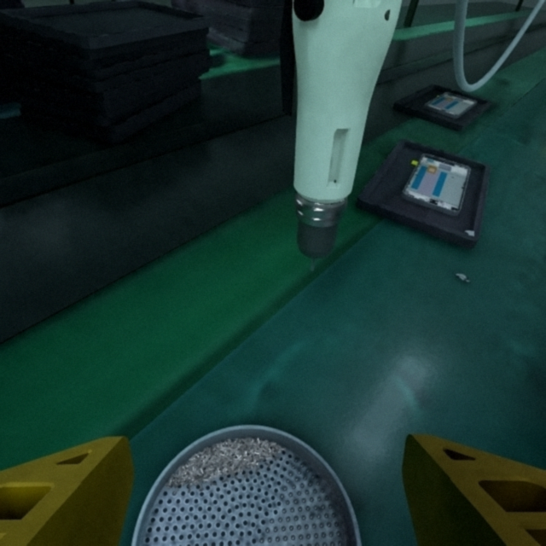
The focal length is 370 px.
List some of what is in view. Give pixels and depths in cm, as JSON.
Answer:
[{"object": "black tray", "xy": [82, 25], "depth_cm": 51.5}, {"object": "round metal screw tray", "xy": [235, 511], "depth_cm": 20.7}]

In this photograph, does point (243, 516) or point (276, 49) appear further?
point (276, 49)

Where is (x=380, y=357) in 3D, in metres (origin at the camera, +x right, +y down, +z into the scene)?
(0.089, 0.070, 0.305)

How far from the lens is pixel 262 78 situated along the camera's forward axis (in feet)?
2.771

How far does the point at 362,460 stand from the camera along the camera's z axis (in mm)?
242

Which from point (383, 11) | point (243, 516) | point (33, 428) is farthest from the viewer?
point (33, 428)

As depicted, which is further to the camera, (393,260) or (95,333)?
(393,260)

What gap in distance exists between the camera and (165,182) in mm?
464

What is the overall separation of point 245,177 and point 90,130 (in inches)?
9.11

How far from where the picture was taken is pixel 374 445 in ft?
0.820

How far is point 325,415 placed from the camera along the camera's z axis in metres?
0.262

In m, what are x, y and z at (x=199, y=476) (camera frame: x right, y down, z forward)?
(-0.043, 0.119, 0.216)

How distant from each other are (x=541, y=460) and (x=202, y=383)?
243 mm

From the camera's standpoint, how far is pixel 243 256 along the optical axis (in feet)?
1.238

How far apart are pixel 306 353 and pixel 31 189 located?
0.357m

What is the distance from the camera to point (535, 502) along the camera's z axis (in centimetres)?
6.4

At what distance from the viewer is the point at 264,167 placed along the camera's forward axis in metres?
0.525

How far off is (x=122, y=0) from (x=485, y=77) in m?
0.601
